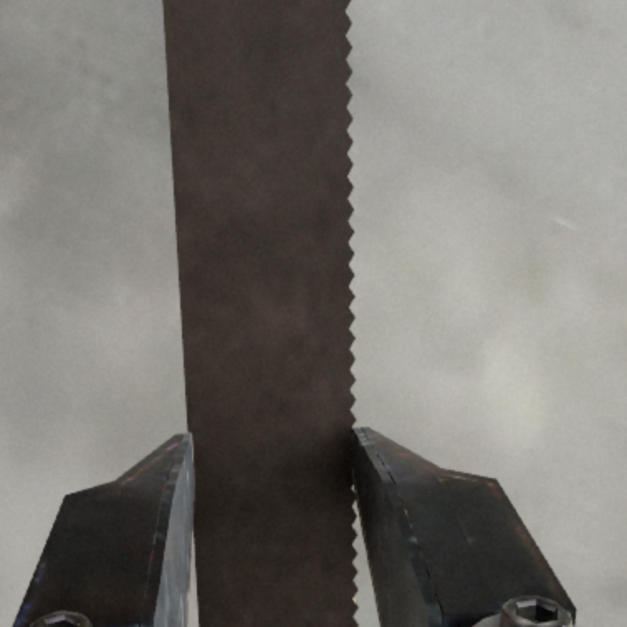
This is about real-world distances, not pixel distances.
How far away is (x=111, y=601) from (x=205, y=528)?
0.186 feet

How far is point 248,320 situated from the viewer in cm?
13.0

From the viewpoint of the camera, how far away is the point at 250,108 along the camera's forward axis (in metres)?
0.127

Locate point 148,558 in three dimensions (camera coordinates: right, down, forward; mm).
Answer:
(-16, 24, 84)

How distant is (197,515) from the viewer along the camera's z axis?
13.3cm

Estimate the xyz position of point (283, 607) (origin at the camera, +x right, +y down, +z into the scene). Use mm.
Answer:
(-4, 46, 135)

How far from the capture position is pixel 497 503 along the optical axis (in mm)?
95

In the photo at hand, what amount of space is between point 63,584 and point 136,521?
13 millimetres

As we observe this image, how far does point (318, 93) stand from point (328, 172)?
1.0 centimetres

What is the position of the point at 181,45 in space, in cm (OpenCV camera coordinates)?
(-1.8, -3.6, 12.5)

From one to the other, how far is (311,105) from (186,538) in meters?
0.061

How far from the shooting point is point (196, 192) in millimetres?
127

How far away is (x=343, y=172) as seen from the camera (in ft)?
0.422

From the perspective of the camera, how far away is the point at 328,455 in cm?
13.3

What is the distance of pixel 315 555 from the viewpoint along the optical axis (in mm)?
135

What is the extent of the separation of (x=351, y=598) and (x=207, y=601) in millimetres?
22

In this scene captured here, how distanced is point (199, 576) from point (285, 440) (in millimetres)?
25

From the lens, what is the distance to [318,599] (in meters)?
0.135
